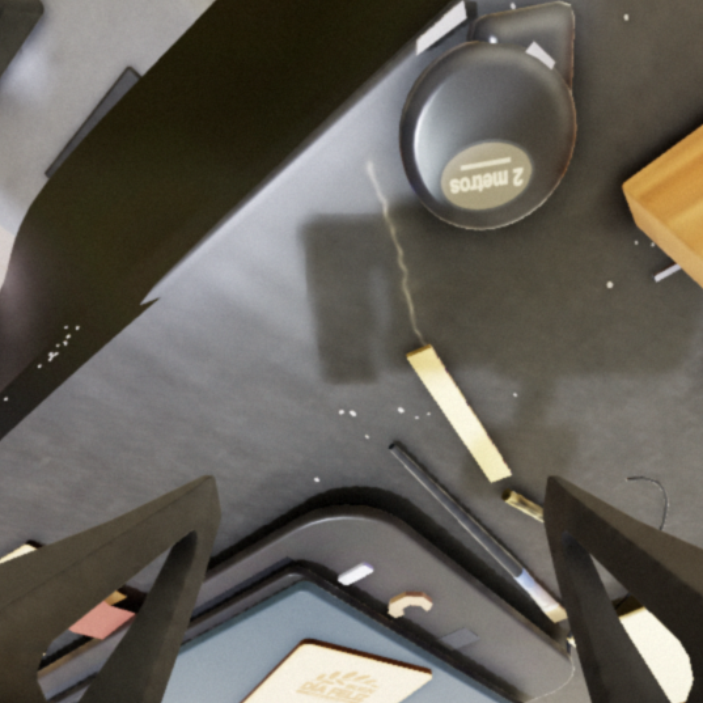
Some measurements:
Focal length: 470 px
For the paintbrush @ <545, 602> versus the spot at <114, 478>, closer to the camera is the spot at <114, 478>.
Subtracting the depth of the black tape measure @ <505, 147> from that of the spot at <202, 631> gives 5.4 inches.
From where the picture was taken, the short tan wood strip @ <461, 411> is about 8.1 inches away.
Measured point to point, the spot at <202, 631> and the black tape measure @ <505, 147> are 10.9 inches apart.
